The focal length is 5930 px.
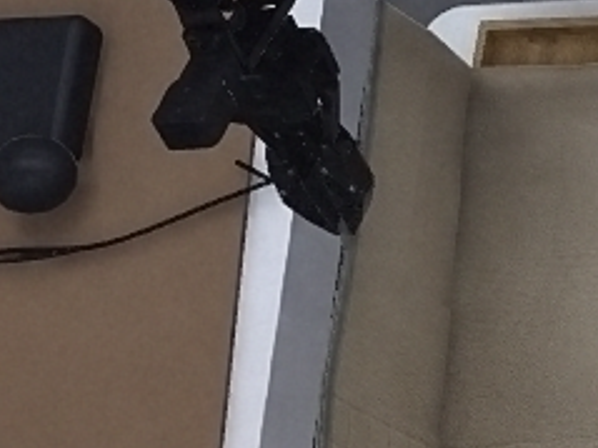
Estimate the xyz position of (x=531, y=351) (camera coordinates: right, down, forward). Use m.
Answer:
(0.180, 0.099, 4.599)

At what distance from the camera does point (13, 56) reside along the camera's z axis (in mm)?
5820

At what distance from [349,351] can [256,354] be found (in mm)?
1116

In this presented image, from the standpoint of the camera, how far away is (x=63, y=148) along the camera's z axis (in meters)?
5.74

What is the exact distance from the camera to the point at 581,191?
182.37 inches

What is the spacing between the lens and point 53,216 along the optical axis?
5.79 meters

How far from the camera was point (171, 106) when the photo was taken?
432.1cm

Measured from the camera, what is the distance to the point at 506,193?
465.6 centimetres

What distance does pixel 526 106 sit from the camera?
467.4 cm

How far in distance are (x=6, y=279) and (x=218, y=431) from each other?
320 millimetres

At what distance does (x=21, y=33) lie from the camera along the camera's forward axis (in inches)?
229.33

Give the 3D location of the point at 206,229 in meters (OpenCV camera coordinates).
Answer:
(-0.089, 0.005, 5.690)
